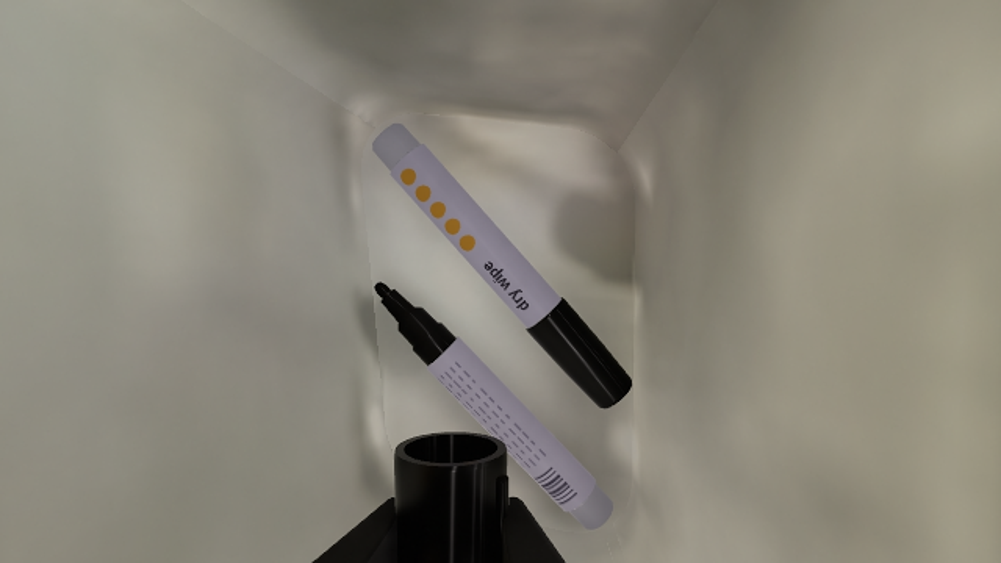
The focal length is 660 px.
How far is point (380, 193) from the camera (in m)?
0.247
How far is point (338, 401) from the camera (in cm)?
21.7
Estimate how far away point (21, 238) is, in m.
0.111
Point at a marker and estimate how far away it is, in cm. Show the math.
Position in the image: (432, 346)
Edges: (375, 283), (606, 522)
Span in the image = sqrt((606 - 375)**2 + (522 - 283)**2) = 332 px
Physical span ~ 12.2 cm
Depth = focal length * physical span / span in the image = 660 * 12.2 / 332 = 24.3 cm
